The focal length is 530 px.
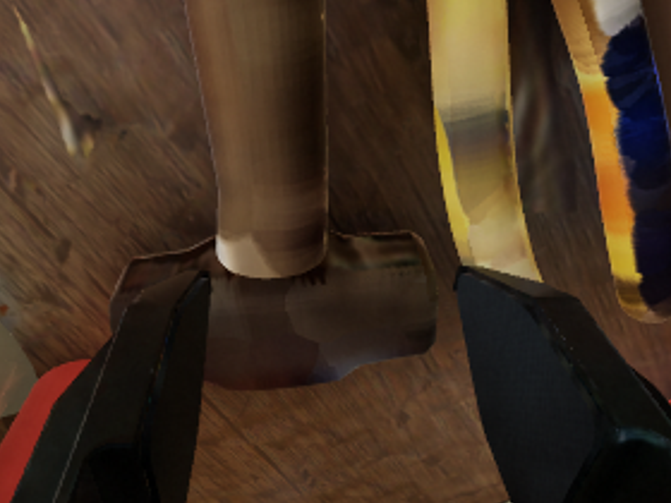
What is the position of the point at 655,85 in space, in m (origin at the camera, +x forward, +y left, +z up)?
(0.128, -0.068, 0.034)

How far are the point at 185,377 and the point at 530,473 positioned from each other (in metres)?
0.053

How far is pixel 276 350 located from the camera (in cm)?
14.0

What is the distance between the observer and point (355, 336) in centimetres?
14.0

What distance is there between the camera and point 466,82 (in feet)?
0.407

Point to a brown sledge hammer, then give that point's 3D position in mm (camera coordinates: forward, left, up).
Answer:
(348,298), at (135, -2, -13)

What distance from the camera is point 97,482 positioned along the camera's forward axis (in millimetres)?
56

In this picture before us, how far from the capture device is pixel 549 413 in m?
0.072

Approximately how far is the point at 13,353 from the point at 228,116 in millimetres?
122

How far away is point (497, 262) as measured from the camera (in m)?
0.139

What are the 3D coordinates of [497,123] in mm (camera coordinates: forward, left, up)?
(127, -35, 27)

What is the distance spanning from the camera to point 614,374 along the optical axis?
0.223ft

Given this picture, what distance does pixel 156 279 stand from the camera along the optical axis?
0.141 metres

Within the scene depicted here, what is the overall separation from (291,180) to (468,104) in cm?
4.3
